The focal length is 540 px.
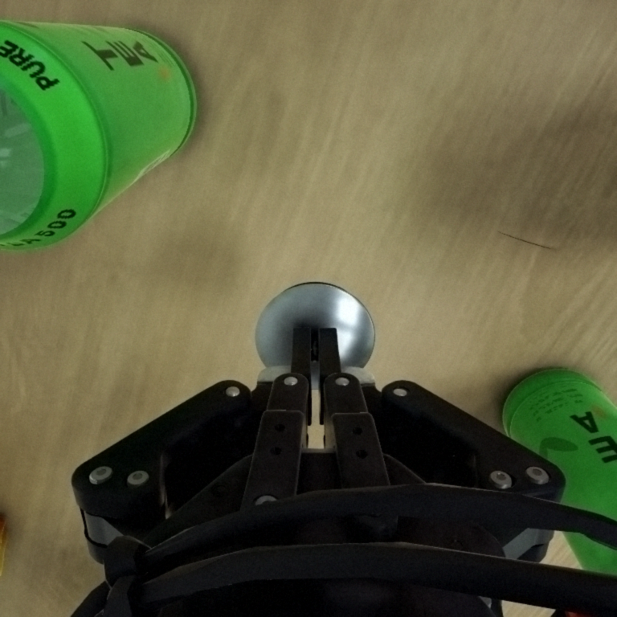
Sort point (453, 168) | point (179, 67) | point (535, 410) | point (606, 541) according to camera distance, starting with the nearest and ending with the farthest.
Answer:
point (606, 541), point (179, 67), point (453, 168), point (535, 410)

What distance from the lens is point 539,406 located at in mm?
342

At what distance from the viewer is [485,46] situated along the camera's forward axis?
0.29 meters

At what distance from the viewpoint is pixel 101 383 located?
0.37 m

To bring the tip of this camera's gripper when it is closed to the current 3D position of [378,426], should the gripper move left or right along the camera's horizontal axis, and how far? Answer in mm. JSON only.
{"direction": "right", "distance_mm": 20}

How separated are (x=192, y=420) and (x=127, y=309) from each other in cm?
21.2

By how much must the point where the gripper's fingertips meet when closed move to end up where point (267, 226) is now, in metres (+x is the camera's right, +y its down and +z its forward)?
(-0.028, -0.067, 0.105)

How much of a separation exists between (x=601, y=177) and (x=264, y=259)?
20.5cm

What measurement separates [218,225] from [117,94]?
14.9 centimetres

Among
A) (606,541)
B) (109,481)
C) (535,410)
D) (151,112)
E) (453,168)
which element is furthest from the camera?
(535,410)

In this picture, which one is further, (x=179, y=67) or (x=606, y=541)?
(x=179, y=67)

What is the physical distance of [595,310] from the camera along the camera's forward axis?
0.35 meters

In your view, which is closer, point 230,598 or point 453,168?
point 230,598

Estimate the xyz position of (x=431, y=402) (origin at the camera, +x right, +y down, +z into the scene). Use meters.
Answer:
(0.038, 0.029, 0.165)

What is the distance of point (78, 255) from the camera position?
0.33m

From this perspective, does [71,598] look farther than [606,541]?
Yes

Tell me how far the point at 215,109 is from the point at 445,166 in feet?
0.44

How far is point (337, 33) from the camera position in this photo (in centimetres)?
28.3

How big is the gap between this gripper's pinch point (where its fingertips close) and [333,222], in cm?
12.6

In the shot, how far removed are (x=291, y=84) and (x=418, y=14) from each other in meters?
0.07

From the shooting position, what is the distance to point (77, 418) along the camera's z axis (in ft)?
1.26

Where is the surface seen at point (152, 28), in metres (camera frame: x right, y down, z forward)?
(-0.082, -0.146, 0.281)

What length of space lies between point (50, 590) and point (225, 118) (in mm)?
416

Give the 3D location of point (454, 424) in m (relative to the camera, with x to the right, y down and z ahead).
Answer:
(0.042, 0.034, 0.156)

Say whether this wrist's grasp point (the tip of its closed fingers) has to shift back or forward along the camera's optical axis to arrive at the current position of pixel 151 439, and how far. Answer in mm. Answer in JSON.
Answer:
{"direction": "back", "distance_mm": 73}

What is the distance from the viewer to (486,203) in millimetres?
322

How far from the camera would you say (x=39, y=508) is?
1.374ft
